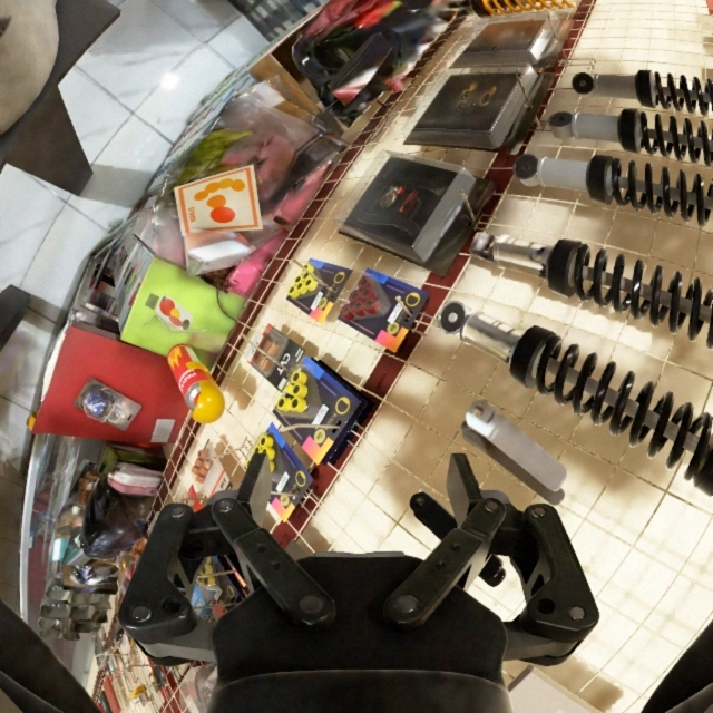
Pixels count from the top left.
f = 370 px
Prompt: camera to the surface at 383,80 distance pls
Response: 575mm

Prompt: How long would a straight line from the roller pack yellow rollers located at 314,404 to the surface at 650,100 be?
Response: 572mm

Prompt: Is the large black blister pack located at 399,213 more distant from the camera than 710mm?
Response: no

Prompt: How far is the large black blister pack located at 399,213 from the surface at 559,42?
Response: 419mm

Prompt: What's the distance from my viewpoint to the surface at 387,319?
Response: 429mm

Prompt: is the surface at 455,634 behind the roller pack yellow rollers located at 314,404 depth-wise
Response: no

